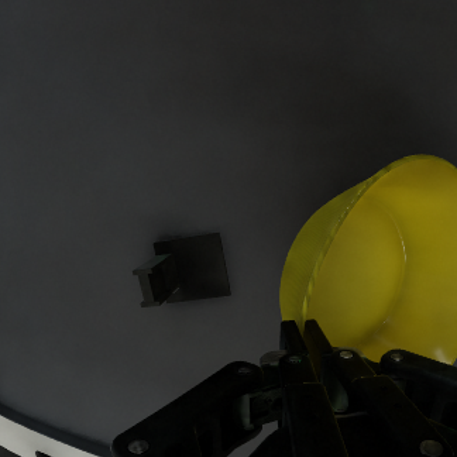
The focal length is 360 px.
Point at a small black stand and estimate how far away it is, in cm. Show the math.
Location: (175, 261)
Opposite edges: (175, 238), (184, 301)
Apparent size = √((184 - 175)² + (301 - 238)²) = 64 px
Physical size ≈ 5.9 cm
Distance from the camera = focal length · physical size / apparent size = 360 · 5.9 / 64 = 33.2 cm
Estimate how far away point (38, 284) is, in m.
0.36
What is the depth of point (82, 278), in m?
0.35
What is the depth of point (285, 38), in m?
0.25
